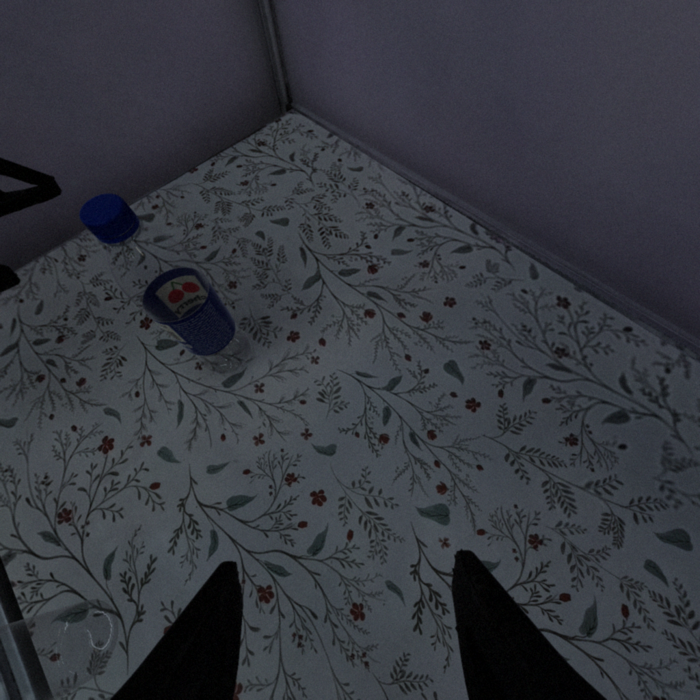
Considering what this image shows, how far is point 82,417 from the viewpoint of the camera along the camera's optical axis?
16.22 inches

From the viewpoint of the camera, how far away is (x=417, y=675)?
11.53 inches

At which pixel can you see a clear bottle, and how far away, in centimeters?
(179, 297), 28.0 centimeters

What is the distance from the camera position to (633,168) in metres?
0.357

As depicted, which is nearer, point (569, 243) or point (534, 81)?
point (534, 81)

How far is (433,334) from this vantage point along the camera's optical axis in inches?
17.18

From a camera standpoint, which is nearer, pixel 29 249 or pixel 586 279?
pixel 586 279

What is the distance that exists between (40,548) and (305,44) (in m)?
0.789

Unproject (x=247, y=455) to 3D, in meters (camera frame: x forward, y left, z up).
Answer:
(0.382, 0.116, -0.119)

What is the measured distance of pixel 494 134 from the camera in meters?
0.439

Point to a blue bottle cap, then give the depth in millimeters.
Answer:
[106, 219], 220 millimeters

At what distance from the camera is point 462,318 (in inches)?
17.48

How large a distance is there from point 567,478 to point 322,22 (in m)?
0.707

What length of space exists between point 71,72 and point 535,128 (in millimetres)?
609

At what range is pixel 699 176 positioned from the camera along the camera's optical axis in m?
0.323

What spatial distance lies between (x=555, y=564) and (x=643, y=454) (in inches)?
6.05

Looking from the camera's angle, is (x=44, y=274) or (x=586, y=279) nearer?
(x=586, y=279)

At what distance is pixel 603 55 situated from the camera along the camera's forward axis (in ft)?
1.041

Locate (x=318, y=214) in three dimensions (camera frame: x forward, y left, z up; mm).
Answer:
(540, 49, 214)
